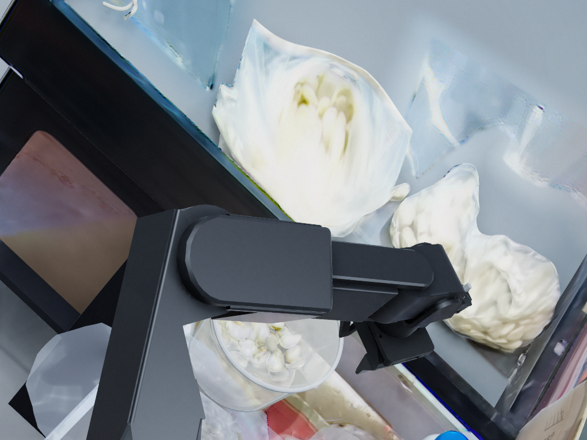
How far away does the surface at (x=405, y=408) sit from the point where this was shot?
182cm

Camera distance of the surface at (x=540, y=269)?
191cm

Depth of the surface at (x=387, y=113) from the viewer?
188cm

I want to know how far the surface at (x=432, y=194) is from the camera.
190cm

